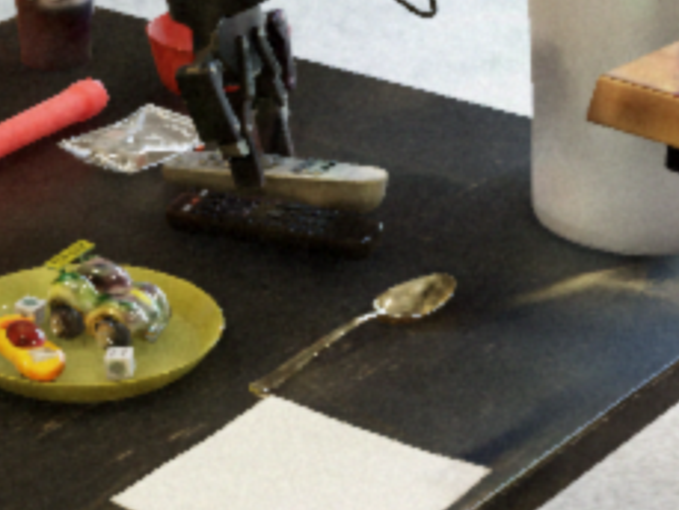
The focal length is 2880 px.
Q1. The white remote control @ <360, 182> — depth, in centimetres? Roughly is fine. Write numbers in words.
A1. two hundred centimetres

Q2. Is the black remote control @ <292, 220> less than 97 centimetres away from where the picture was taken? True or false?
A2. false

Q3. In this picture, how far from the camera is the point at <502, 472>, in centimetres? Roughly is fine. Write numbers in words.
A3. one hundred seventy-six centimetres

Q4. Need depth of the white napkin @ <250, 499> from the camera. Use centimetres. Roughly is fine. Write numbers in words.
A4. one hundred seventy-two centimetres

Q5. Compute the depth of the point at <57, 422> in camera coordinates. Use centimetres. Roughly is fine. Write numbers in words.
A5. one hundred eighty-one centimetres

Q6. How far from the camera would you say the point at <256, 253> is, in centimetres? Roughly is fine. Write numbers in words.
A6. two hundred six centimetres

